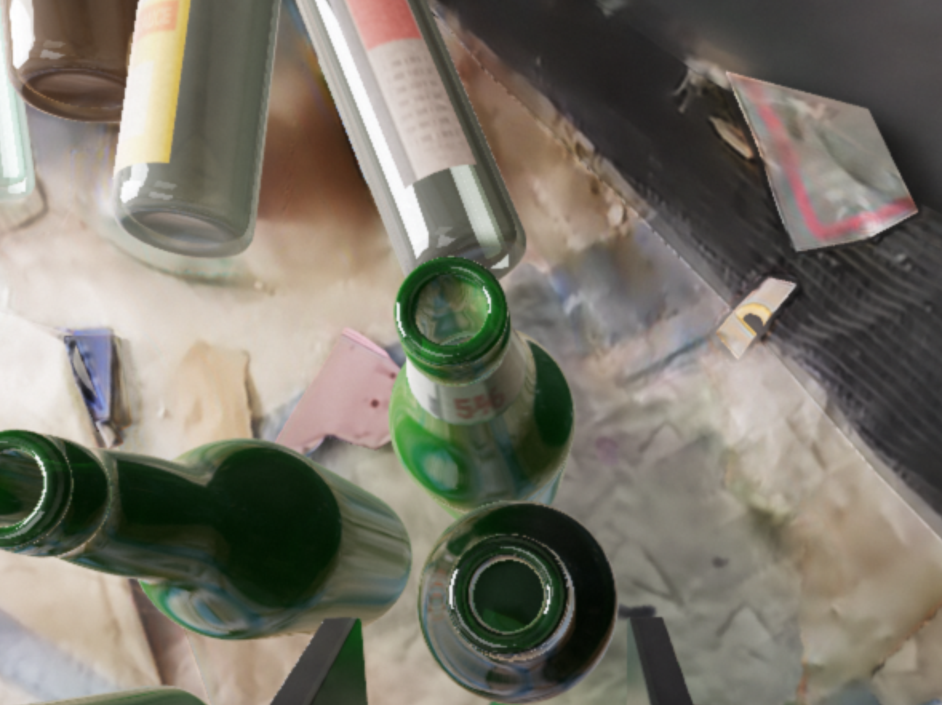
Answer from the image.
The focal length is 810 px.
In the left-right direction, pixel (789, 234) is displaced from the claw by 142 mm right.
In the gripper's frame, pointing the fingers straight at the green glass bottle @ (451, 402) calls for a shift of 16 mm left and 41 mm up.
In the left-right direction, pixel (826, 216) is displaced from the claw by 163 mm right.
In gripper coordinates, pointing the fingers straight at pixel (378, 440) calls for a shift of 82 mm left and 17 mm down.
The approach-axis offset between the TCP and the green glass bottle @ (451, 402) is 63 mm.
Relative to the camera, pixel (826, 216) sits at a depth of 449 mm.
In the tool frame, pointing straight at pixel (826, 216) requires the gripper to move up.
